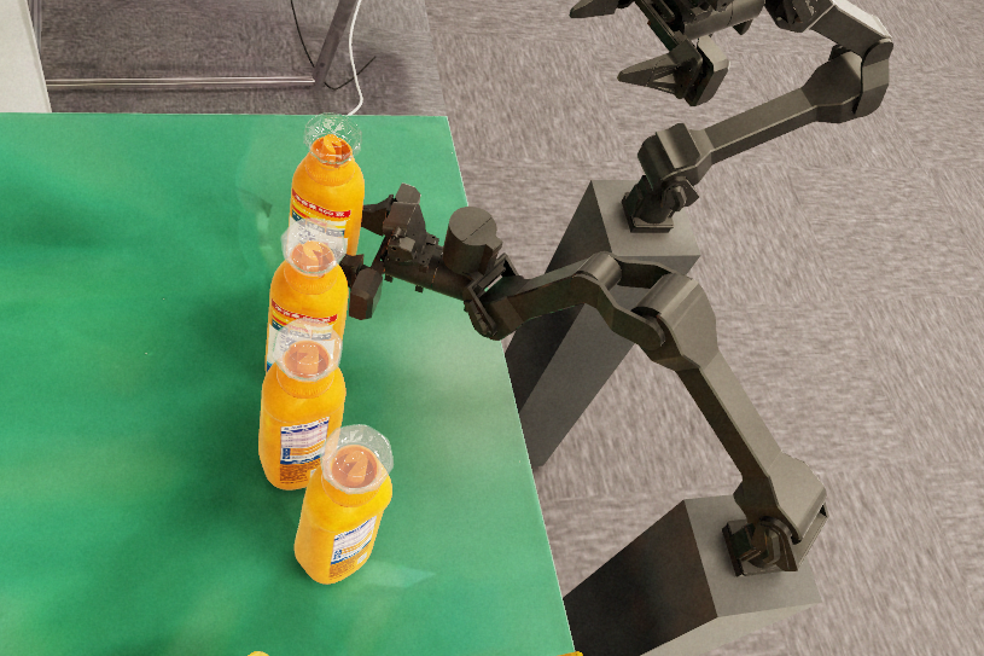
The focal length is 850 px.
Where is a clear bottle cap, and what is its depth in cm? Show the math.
Position in the image: (338, 141)
Opposite edges: (312, 118), (352, 158)
Apparent span = √((352 - 312)² + (158 - 118)²) = 57 px
Actual span ≈ 6.4 cm
Depth = focal length · actual span / apparent span = 850 · 6.4 / 57 = 95.4 cm
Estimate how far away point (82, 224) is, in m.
1.16
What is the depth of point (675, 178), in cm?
112.7
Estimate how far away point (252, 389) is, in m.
1.09
